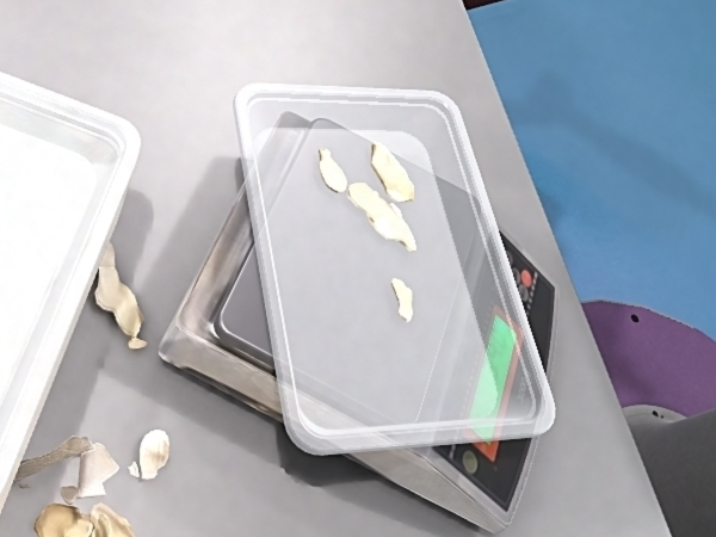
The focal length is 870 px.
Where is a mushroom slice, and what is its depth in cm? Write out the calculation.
Position in the image: (396, 187)
Edges: (372, 143), (406, 201)
Size in the image = √((406 - 372)² + (201 - 143)²) = 67 px
Real size ≈ 4.7 cm
Distance from the camera = focal length × real size / size in the image = 870 × 4.7 / 67 = 61.0 cm
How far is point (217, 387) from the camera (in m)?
0.548
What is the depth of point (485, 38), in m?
1.940
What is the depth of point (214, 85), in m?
0.706
